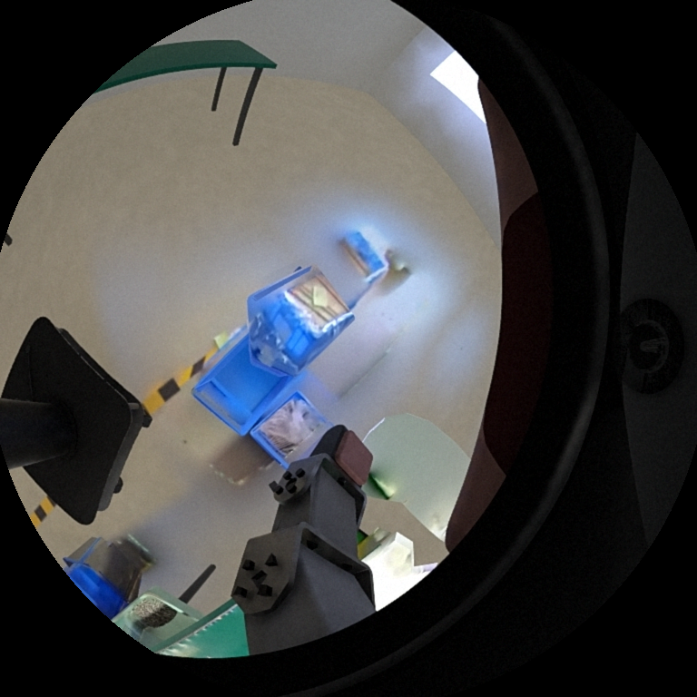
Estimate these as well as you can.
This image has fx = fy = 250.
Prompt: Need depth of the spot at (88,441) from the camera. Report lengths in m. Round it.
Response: Roughly 0.43 m.

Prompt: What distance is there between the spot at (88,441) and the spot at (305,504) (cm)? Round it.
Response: They're about 90 cm apart.

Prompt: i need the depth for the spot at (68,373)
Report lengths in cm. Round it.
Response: 43 cm, roughly.

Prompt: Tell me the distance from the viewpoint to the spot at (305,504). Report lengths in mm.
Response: Depth: 76 mm.

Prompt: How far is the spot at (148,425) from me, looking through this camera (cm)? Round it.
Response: About 77 cm from the camera.

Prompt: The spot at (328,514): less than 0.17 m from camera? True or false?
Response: True

